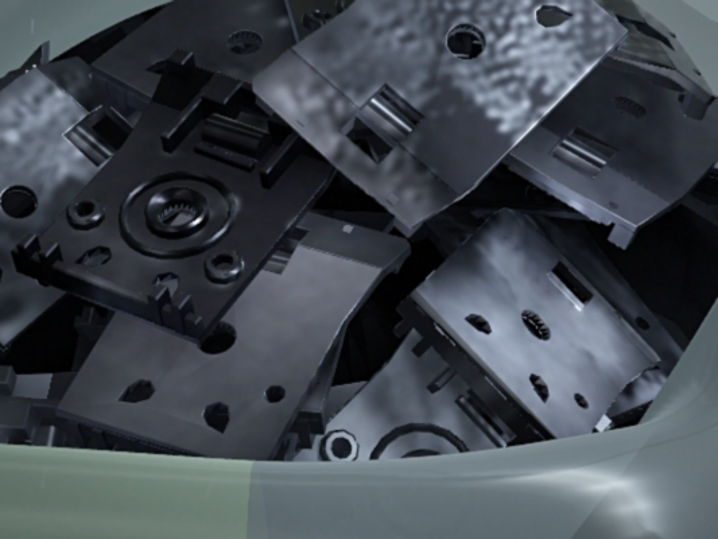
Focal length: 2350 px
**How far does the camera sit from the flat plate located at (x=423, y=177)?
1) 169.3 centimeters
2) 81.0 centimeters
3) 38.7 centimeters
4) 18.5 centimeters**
3

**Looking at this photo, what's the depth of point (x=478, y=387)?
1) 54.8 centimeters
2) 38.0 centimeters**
2

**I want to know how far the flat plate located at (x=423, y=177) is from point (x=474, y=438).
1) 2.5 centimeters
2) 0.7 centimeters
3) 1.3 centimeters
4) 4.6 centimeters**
4

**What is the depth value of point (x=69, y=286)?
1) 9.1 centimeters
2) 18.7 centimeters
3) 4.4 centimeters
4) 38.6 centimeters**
4

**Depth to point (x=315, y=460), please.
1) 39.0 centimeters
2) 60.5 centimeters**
1

